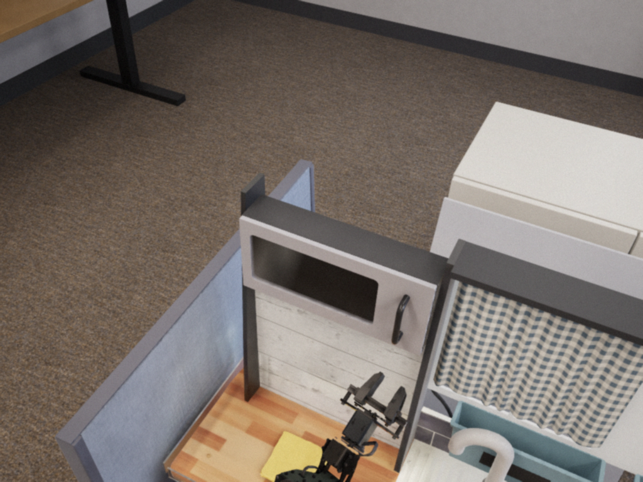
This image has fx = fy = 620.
Give the depth of the tap spout at (469, 439) relative to the camera. [centimetres] Number only.
98.7
Check whether the distance from the camera to the surface at (282, 439) exceeds 60 centimeters. True or false?
true
what depth is the microwave door at (387, 310) at
[centimetres] Number only.
91.9
If you measured straight from the tap spout at (469, 439) to the microwave door at (387, 310) with a ruler, what would you get? [centimetres] Number only.
26.5
Could you work out the distance between the surface at (519, 383) and the surface at (505, 299)? [centimetres] Number only.
17.8
How far is it from the surface at (494, 201) over to the surface at (397, 205)? [centimetres] Number only.
109.7
Under 330 centimeters from the camera, the surface at (59, 230)? True or false?
true
Distance, the surface at (282, 439) to the surface at (285, 181)? [centimetres] Number only.
57.2
